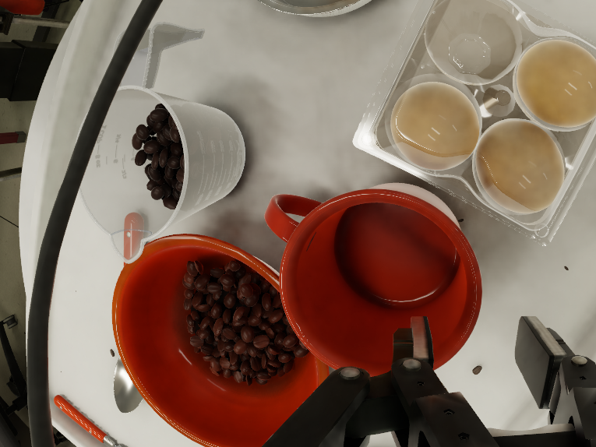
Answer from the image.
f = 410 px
<question>Work out which of point (x=92, y=71) and the red handled knife at (x=100, y=434) is closer to the camera. Answer in a sentence.</question>
<answer>That's point (x=92, y=71).</answer>
<question>Depth reading at point (x=256, y=413)? Answer in a sentence.</question>
<answer>The depth is 11.0 inches.</answer>
<question>What is the distance between point (x=202, y=292) and the red handled knife at (x=100, y=434), measured point to point? Tell me briefly.</question>
<answer>Close to 10.9 inches.</answer>
